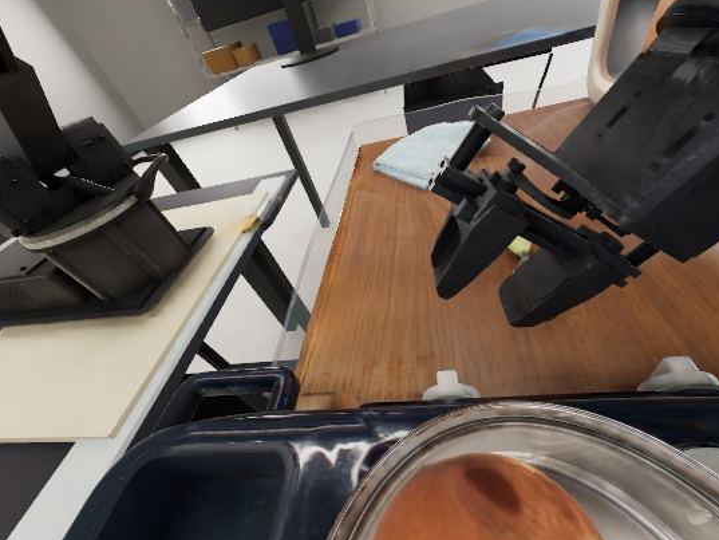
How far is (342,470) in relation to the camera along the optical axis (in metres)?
0.111

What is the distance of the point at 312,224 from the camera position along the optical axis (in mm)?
1663

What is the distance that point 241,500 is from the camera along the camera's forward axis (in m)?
0.145

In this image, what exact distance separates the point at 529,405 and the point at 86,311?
14.17 inches

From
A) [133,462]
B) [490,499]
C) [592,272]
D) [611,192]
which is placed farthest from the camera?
[133,462]

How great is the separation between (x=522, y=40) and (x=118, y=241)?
0.604m

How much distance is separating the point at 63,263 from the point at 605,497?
1.175 ft

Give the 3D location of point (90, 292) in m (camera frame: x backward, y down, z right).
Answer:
(-0.307, 0.021, -0.248)

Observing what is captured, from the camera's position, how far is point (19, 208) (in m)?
0.237

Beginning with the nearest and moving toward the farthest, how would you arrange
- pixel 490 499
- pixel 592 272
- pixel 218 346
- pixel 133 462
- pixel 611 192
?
pixel 490 499 → pixel 611 192 → pixel 592 272 → pixel 133 462 → pixel 218 346

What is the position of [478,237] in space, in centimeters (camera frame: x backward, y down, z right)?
(-10.1, -1.1, 4.3)

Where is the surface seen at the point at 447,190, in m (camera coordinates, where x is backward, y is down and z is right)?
(-0.099, -0.027, 0.031)

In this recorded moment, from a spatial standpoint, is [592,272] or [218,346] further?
[218,346]

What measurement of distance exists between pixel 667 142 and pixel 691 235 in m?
0.024

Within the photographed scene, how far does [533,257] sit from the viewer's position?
13.2 cm

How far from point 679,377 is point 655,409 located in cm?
2.6

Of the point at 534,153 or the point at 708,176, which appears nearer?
the point at 708,176

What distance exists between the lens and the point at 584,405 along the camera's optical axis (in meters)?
0.101

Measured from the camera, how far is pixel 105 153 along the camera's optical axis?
27.9cm

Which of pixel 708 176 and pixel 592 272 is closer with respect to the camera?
pixel 708 176

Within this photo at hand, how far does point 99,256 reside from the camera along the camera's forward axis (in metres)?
0.264

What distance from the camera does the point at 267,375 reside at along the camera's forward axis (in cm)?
15.8

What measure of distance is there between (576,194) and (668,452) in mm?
69
